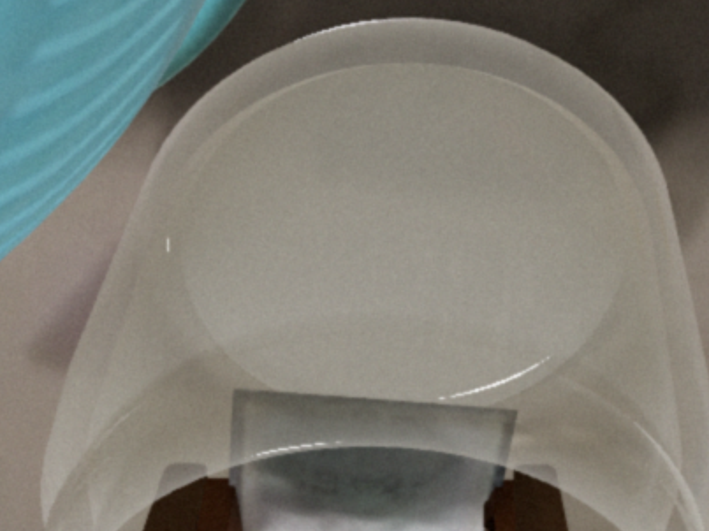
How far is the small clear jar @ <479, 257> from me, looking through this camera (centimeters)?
13.1 centimeters
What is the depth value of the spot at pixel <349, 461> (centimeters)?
14.0 centimeters
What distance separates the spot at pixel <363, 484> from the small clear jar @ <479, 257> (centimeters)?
2.7 centimeters
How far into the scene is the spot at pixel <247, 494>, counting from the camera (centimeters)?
14.8 centimeters
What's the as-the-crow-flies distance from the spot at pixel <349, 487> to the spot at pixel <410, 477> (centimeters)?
0.6 centimeters
